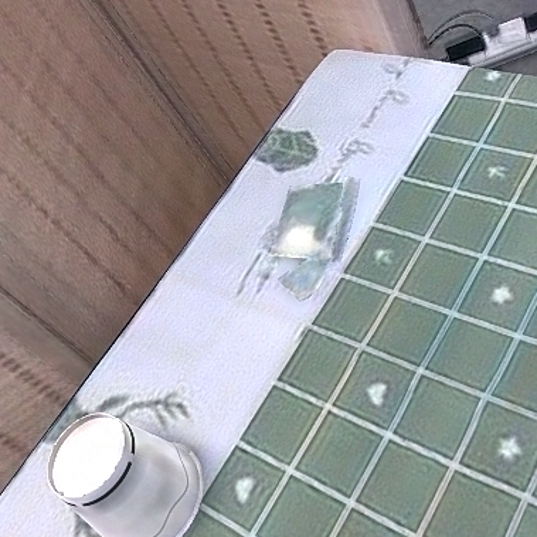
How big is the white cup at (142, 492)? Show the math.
True size ≈ 10.3 cm
Edges: (73, 423), (184, 534)
Size in pixels = √((184 - 73)² + (534 - 423)²) = 157 px
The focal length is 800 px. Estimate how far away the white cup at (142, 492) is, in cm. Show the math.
Distance from the camera = focal length · true size / size in pixels = 800 · 10.3 / 157 = 52.5 cm
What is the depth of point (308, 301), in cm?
60.9
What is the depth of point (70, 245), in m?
0.79
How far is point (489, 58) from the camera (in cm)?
178.7
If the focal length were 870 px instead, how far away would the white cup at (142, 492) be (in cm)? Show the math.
Distance from the camera = focal length · true size / size in pixels = 870 · 10.3 / 157 = 57.1 cm
